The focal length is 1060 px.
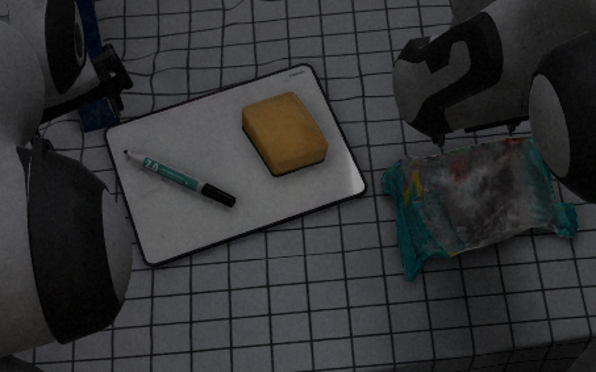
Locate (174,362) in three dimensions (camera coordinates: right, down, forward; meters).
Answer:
(-0.149, 0.212, 1.282)

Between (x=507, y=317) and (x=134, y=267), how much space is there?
1.532 ft

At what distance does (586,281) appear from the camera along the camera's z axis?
1.306 meters

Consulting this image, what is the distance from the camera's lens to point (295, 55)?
1502 millimetres

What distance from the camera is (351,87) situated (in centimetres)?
147.0

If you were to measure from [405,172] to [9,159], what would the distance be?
826mm

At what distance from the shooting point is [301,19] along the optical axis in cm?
153.5

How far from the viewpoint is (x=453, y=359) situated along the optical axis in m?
1.272

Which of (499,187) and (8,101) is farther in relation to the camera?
(499,187)

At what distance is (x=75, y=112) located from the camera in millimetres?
1470

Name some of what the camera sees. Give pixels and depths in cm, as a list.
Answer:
- marker (157,166): 139.5 cm
- whiteboard (157,209): 138.1 cm

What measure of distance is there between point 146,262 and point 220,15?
0.407 metres

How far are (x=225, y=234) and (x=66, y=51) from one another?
1.538 ft

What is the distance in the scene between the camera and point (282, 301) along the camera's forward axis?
131.5 cm

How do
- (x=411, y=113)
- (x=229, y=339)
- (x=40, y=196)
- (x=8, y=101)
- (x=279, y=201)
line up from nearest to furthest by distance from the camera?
1. (x=40, y=196)
2. (x=8, y=101)
3. (x=411, y=113)
4. (x=229, y=339)
5. (x=279, y=201)

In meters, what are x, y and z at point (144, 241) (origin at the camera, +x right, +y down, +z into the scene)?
(-0.196, 0.070, 1.359)

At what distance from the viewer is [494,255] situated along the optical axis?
1.332m

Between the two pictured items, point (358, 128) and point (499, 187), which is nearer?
point (499, 187)
